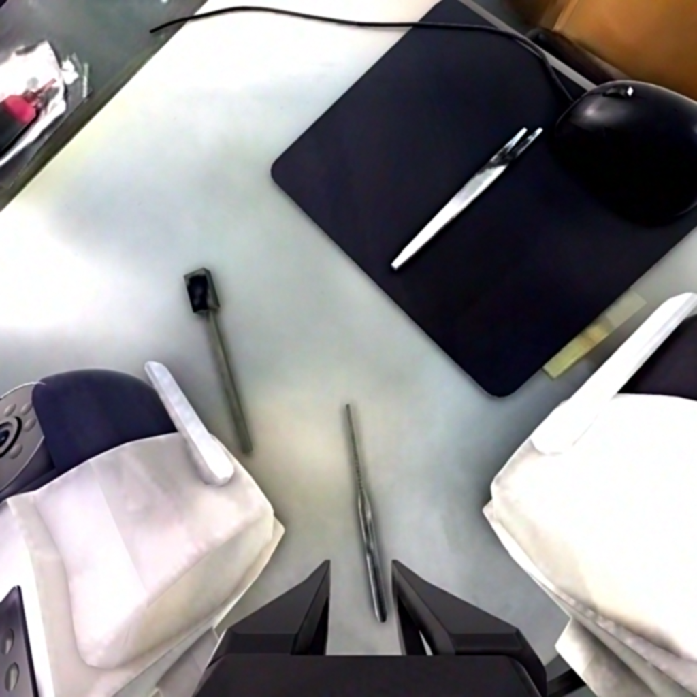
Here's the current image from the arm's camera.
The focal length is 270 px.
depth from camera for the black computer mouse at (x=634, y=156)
181 millimeters or so.
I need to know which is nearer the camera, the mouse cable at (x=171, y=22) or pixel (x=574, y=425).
Closer: pixel (x=574, y=425)
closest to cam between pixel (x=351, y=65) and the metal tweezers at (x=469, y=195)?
The metal tweezers at (x=469, y=195) is nearer.
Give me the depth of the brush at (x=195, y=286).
Maybe 239 millimeters.
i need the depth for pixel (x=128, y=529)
About 119 millimeters from the camera.
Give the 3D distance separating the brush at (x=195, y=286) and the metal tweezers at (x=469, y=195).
Close to 243 millimeters.
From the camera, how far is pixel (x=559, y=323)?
The camera is 201 millimeters from pixel (x=559, y=323).
